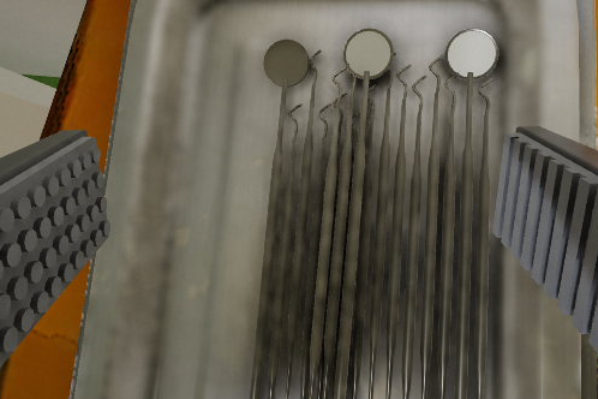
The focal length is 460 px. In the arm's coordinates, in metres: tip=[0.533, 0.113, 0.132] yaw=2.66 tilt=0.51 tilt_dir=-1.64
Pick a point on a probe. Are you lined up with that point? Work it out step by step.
Probe: pixel (444, 344)
Spot straight below the gripper: (348, 192)
Error right in the picture ≈ 0.035 m
Error up in the picture ≈ -0.058 m
Picture right, in the arm's axes = (cos(yaw), sin(yaw)) = (cos(2.66), sin(2.66)) = (-0.886, 0.463)
Picture up, in the arm's axes = (-sin(yaw), cos(yaw)) = (-0.463, -0.886)
Move = error right × picture right + error up × picture up = 0.035 × (-0.886, 0.463) + (-0.058) × (-0.463, -0.886) = (-0.004, 0.068) m
Goal = tip + move = (0.533, 0.113) + (-0.004, 0.068) = (0.529, 0.181) m
Length of the move = √((-0.004)² + 0.068²) = 0.068 m
Lined up (within 0.02 m)? 0.068 ≥ 0.02, so no
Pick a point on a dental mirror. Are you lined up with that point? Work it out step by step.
Dental mirror: pixel (286, 72)
Spot straight below the gripper: (348, 192)
Error right in the picture ≈ -0.026 m
Error up in the picture ≈ 0.055 m
Picture right, in the arm's axes = (cos(yaw), sin(yaw)) = (cos(2.66), sin(2.66)) = (-0.886, 0.463)
Picture up, in the arm's axes = (-sin(yaw), cos(yaw)) = (-0.463, -0.886)
Move = error right × picture right + error up × picture up = -0.026 × (-0.886, 0.463) + 0.055 × (-0.463, -0.886) = (-0.002, -0.061) m
Goal = tip + move = (0.533, 0.113) + (-0.002, -0.061) = (0.531, 0.052) m
Length of the move = √((-0.002)² + (-0.061)²) = 0.061 m
Lined up (within 0.02 m)? 0.061 ≥ 0.02, so no
